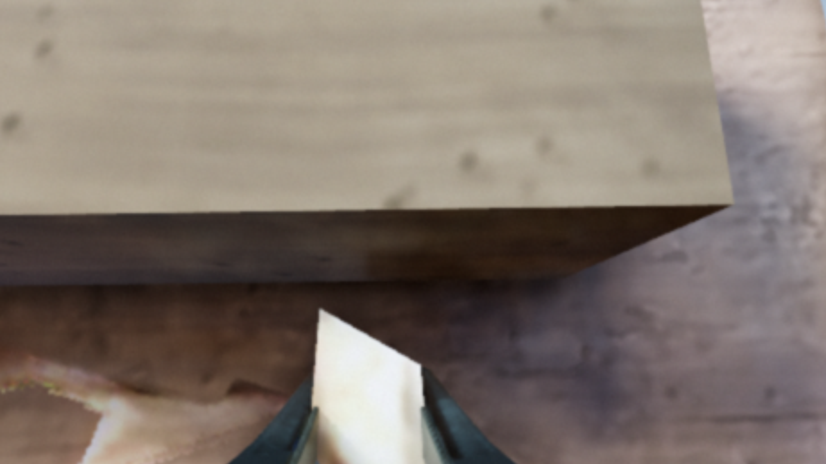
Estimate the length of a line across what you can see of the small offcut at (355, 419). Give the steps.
Real size ≈ 2.0 cm
Endpoints: (319, 423), (420, 414)
Size in pixels = √((420 - 319)² + (423 - 414)²) = 101 px
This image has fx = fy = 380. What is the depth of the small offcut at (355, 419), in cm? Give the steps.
Depth = focal length × real size / size in pixels = 380 × 2.0 / 101 = 7.5 cm
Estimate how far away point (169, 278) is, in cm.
11.8
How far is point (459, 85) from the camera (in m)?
0.069
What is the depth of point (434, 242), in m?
0.084
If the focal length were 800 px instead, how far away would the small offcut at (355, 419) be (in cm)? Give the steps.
Depth = focal length × real size / size in pixels = 800 × 2.0 / 101 = 15.8 cm
